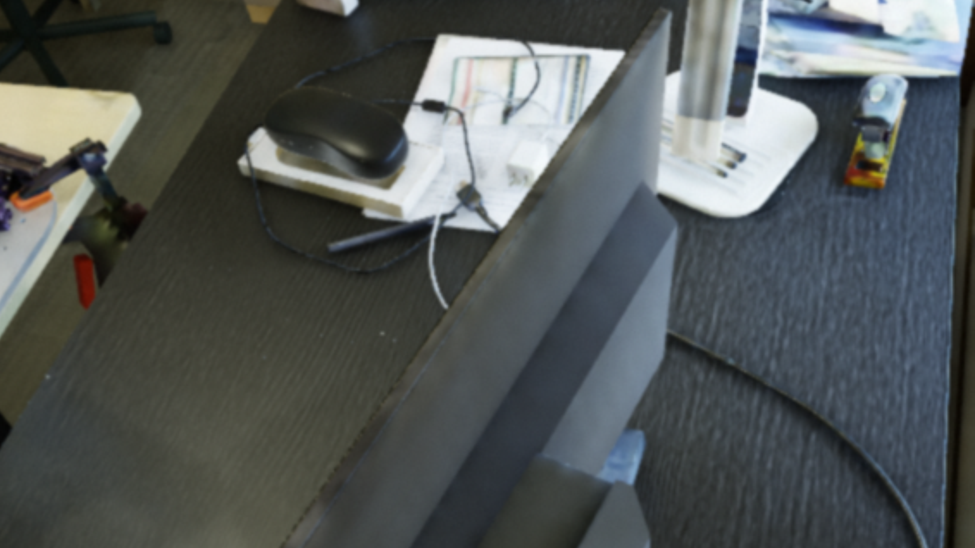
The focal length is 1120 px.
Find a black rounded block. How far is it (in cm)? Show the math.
Position in the image: (322, 133)
Opposite edges: (326, 161), (350, 96)
Size in the image = sqrt((350 - 326)^2 + (161 - 96)^2) = 69 px
Real size ≈ 7.4 cm
Distance from the camera = focal length * real size / size in the image = 1120 * 7.4 / 69 = 120.1 cm
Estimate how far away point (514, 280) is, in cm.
56.3
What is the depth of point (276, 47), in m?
1.35
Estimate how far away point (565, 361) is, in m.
0.65
